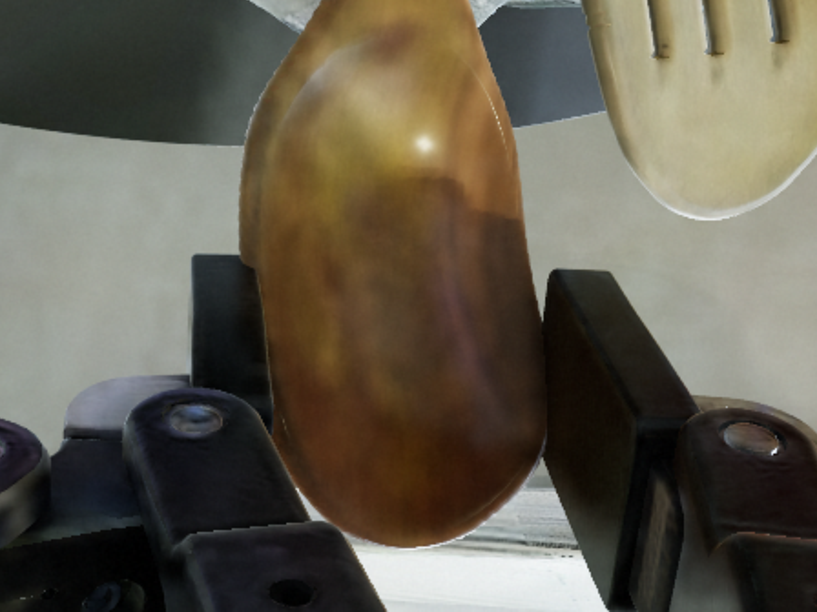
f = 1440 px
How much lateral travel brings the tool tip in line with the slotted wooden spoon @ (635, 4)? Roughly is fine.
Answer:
That's 4 cm to the right.
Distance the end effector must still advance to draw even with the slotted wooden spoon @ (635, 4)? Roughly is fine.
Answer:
5 cm from the fingertips.
